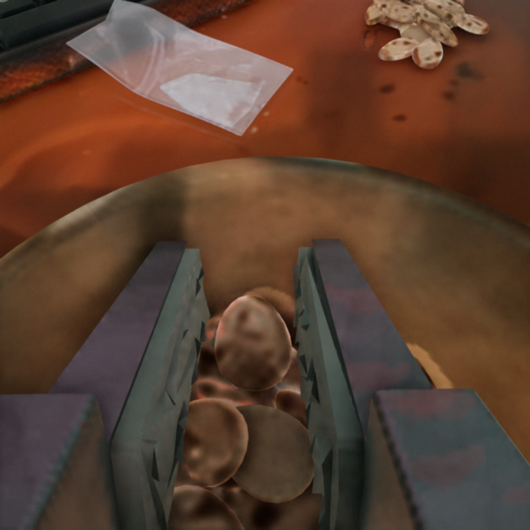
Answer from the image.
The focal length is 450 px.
Prompt: Along the approach direction, how far must the gripper still advance to reach the point at (236,195)? (in inches)
Response: 0.5 inches

Prompt: What's the vertical misalignment between the gripper heading and the point at (407,11), seen in the wrist cam?
(A) down by 2.0 inches (B) up by 2.0 inches
Response: (B) up by 2.0 inches

Prompt: Distance and direction, both horizontal and vertical, from the gripper's aim to the point at (236,195)? (in inches)
Response: left by 0.1 inches; up by 0.5 inches

Prompt: Does the ray from the fingers go within 1.8 inches of the point at (454,280)?
(A) Yes (B) No
Response: (A) Yes

